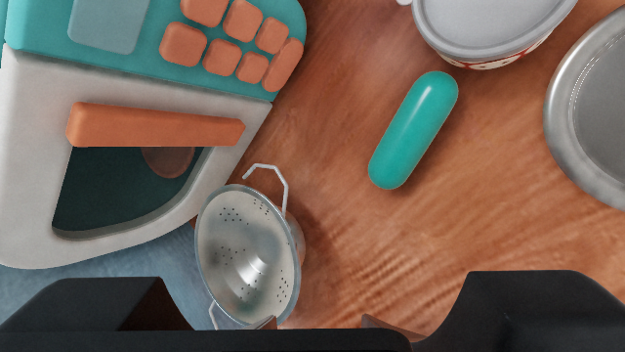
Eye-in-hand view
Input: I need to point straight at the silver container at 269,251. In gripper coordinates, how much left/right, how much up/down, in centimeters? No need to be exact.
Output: Move the gripper 4 centimeters to the left and 2 centimeters down.
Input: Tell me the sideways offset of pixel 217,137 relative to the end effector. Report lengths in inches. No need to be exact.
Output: For pixel 217,137: 3 inches to the left.
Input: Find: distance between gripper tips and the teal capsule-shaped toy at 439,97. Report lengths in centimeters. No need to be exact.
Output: It measures 13 centimeters.
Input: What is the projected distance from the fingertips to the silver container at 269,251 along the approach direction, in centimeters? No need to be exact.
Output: The silver container at 269,251: 8 centimeters.
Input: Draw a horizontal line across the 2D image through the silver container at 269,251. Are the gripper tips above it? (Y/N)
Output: N.
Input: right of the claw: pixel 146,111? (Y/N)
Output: N
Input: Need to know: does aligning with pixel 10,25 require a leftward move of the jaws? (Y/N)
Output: Y
